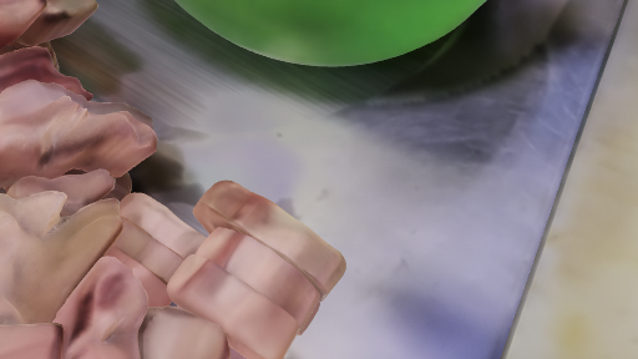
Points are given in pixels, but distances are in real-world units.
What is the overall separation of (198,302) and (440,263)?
0.14 m

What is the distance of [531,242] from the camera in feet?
1.06

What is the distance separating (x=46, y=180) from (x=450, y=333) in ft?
0.69

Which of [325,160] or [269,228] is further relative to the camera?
[325,160]

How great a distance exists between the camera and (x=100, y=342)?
20.8 centimetres

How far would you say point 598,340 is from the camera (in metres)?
0.29

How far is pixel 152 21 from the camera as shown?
14.98 inches

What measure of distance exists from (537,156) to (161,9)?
26.1 centimetres

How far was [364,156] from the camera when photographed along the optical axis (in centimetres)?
34.3

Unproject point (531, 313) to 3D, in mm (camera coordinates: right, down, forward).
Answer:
(107, 67, 291)

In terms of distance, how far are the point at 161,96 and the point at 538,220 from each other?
23.5 centimetres

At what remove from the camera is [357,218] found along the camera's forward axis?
0.32 m

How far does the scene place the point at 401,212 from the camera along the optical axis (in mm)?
327

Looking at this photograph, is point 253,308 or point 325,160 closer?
point 253,308

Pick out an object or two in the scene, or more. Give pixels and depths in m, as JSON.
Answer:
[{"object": "raw meat slice", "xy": [271, 229], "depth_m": 0.241}]

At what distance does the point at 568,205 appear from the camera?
0.32 m

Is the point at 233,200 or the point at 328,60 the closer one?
the point at 233,200

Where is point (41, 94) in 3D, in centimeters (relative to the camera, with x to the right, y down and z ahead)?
(-12.1, -3.7, 25.3)
